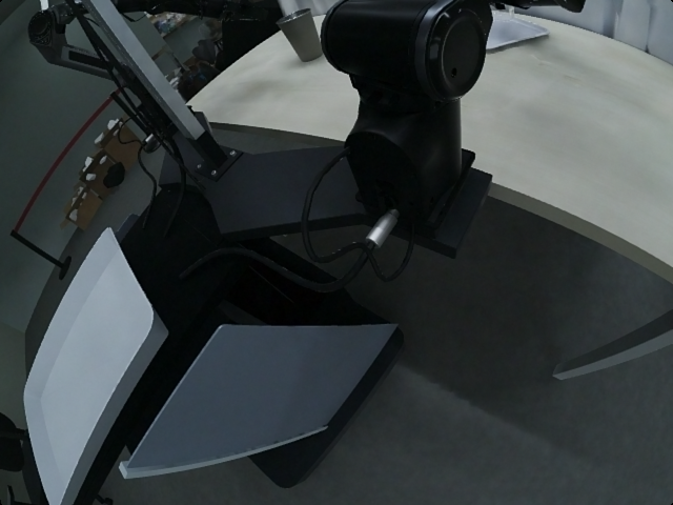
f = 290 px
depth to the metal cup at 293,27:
50.4 cm
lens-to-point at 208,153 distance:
35.9 cm
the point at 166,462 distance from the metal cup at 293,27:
83.5 cm
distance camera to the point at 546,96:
31.0 cm
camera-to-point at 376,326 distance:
68.9 cm
